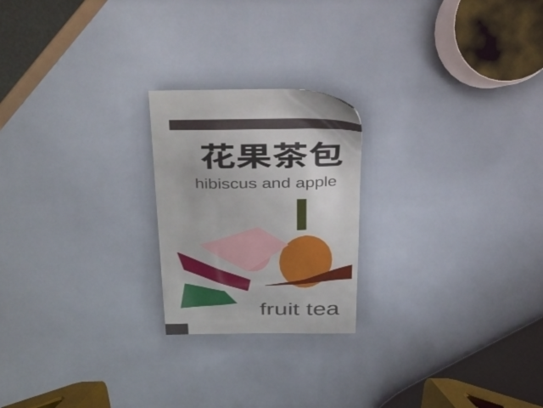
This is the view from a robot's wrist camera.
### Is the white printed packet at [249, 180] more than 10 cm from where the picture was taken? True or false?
true

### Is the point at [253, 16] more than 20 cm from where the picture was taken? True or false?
false

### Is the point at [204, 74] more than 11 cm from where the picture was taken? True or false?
true

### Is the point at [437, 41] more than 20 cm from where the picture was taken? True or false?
false

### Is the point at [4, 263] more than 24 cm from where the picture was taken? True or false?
false

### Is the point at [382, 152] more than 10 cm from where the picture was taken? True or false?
true

